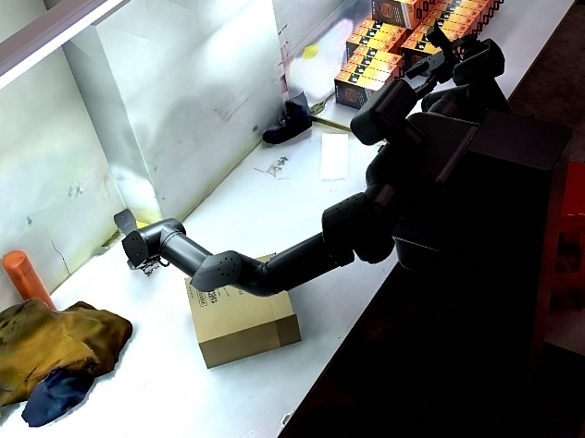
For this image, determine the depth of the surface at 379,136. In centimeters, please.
168
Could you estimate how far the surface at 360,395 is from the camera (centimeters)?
236
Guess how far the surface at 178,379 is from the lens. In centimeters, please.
191
